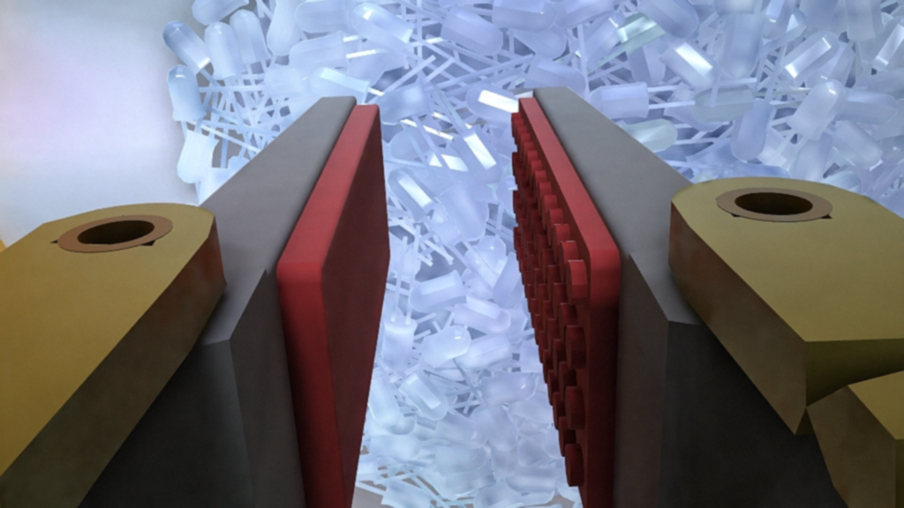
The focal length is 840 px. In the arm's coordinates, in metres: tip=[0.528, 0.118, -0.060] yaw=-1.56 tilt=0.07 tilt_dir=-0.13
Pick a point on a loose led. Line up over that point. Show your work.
Loose led: at (415, 92)
Spot straight below the gripper: (446, 157)
Error right in the picture ≈ -0.005 m
Error up in the picture ≈ 0.010 m
Picture right, in the arm's axes = (cos(yaw), sin(yaw)) = (cos(-1.56), sin(-1.56)) = (0.011, -1.000)
Picture up, in the arm's axes = (-sin(yaw), cos(yaw)) = (1.000, 0.011)
Move = error right × picture right + error up × picture up = -0.005 × (0.011, -1.000) + 0.010 × (1.000, 0.011) = (0.010, 0.005) m
Target = tip + move = (0.528, 0.118) + (0.010, 0.005) = (0.538, 0.123) m
Length of the move = √(0.010² + 0.005²) = 0.011 m
Already lined up (within 0.02 m)? 0.011 < 0.02, so yes
